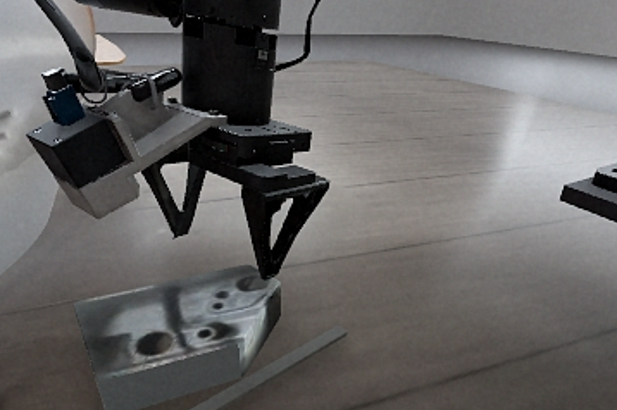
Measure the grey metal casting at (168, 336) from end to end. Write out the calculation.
Real size ≈ 13.3 cm
Endpoints: (89, 360), (280, 303)
Size in pixels = sqrt((280 - 89)^2 + (360 - 303)^2) = 199 px
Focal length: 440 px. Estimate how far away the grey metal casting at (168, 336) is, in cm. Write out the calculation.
Distance = focal length * real size / size in pixels = 440 * 13.3 / 199 = 29.4 cm
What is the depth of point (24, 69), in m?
0.292
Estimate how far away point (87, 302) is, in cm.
31.1
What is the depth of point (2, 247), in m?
0.349
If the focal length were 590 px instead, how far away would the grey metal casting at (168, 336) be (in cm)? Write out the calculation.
Distance = focal length * real size / size in pixels = 590 * 13.3 / 199 = 39.4 cm
